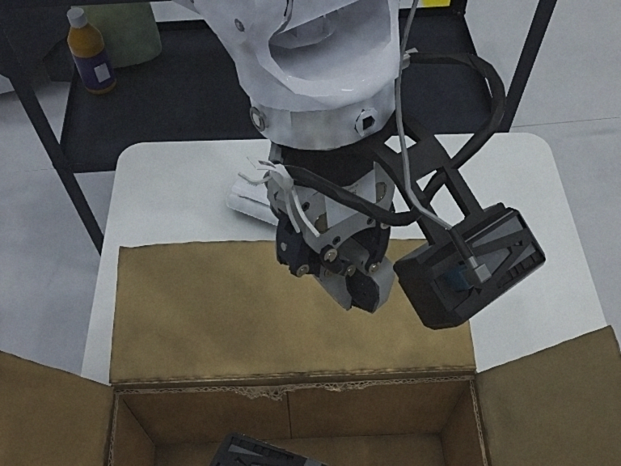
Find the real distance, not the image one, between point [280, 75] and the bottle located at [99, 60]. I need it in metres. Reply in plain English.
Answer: The 3D distance between point [280, 75] and the bottle located at [99, 60] comes to 1.011 m.
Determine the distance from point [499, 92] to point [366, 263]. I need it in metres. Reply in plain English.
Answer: Point [499, 92] and point [366, 263] sit about 0.135 m from each other.
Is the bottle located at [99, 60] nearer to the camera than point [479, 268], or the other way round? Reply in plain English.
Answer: Between the bottle located at [99, 60] and point [479, 268], the nearer to the camera turns out to be point [479, 268].
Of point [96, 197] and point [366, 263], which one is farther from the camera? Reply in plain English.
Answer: Between point [96, 197] and point [366, 263], the one that lies farther from the camera is point [96, 197].
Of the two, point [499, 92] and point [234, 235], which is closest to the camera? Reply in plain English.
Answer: For point [499, 92] versus point [234, 235], closer to the camera is point [499, 92].
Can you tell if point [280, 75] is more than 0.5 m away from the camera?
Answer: no
